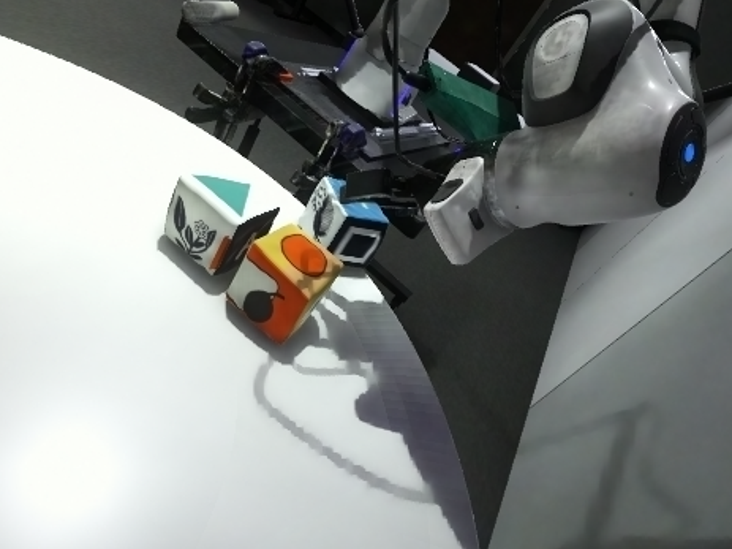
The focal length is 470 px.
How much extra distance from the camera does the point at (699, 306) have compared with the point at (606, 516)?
369 mm
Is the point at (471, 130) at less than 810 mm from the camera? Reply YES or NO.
YES
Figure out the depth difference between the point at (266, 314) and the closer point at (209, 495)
122 mm
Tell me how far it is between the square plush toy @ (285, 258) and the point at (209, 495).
208 mm
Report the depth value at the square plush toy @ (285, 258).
442 mm
